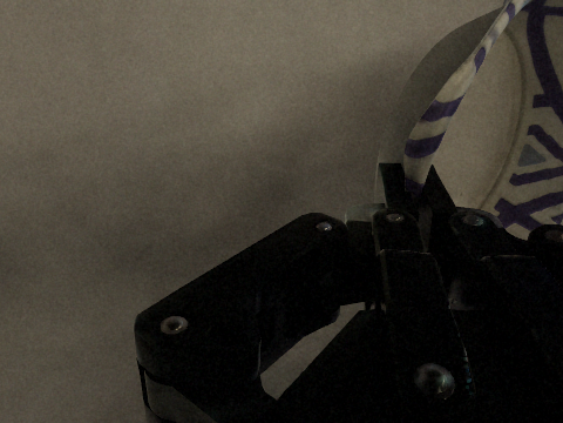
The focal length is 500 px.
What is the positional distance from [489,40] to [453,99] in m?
0.02

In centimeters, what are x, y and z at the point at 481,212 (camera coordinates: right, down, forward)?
(5.7, 0.0, 14.2)

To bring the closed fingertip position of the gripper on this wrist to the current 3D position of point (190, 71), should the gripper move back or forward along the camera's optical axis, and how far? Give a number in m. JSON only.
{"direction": "forward", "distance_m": 0.038}

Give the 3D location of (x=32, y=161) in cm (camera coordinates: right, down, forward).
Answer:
(-9.0, -1.8, 18.1)

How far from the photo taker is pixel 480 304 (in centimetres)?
10.6

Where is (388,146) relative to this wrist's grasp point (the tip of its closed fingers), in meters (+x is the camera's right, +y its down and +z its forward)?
(-0.003, -0.016, 0.004)

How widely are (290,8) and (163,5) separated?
0.213ft

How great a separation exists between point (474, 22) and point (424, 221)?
7.6 cm

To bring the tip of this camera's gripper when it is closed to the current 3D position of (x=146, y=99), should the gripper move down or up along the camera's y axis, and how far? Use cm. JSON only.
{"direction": "up", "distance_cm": 3.8}

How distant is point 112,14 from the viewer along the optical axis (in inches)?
7.08

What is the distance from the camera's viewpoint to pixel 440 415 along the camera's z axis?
0.07 metres

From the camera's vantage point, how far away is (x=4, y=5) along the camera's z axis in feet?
0.52

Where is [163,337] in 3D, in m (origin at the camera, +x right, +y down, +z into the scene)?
(-0.020, 0.022, 0.087)

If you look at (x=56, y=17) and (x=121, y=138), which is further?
(x=121, y=138)

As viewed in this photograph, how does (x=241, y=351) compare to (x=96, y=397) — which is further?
(x=96, y=397)

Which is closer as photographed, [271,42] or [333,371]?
[333,371]

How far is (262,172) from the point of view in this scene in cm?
25.9

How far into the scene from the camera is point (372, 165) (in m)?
0.32

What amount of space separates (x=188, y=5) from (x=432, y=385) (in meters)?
0.17

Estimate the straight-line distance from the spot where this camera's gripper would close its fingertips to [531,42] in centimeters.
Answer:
10.0

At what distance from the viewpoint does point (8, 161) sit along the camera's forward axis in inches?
6.94

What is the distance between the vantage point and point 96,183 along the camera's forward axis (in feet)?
0.66

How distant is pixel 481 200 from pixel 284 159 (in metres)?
0.10

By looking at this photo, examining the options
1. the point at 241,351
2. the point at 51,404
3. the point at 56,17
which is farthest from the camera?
the point at 51,404

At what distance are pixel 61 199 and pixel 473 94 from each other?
17.3cm

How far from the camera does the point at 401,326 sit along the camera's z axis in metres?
0.08

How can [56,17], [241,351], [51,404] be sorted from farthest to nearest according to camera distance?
1. [51,404]
2. [56,17]
3. [241,351]
